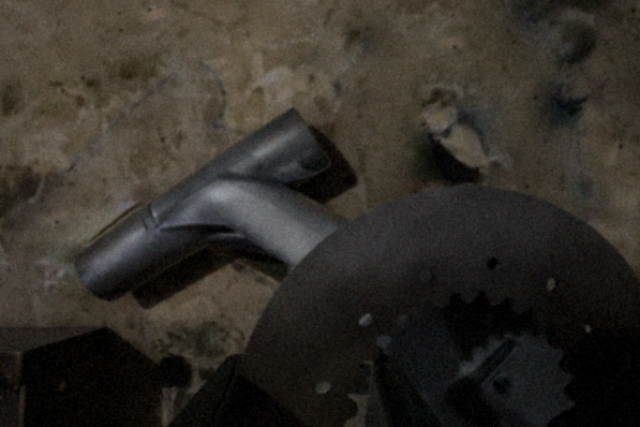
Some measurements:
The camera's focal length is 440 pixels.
What's the sideways correction so the jaws line up with the grey mechanical casting at <270, 212> (cm)?

Left: 3.3 cm.

